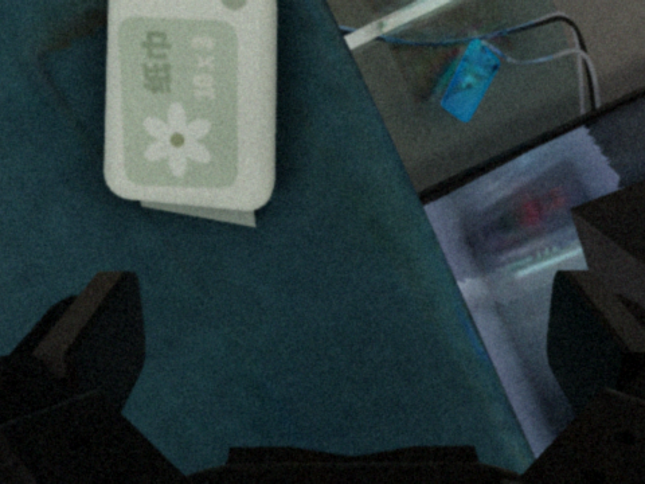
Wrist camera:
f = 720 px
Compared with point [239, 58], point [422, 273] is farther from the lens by 1.8 inches.
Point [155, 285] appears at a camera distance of 11.1 inches.
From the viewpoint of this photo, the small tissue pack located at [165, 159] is 9.7 inches away.
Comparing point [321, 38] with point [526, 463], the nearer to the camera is point [321, 38].
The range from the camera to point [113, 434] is 3.3 inches.
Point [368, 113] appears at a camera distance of 10.4 inches.
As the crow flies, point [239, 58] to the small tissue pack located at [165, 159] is 1.7 inches.
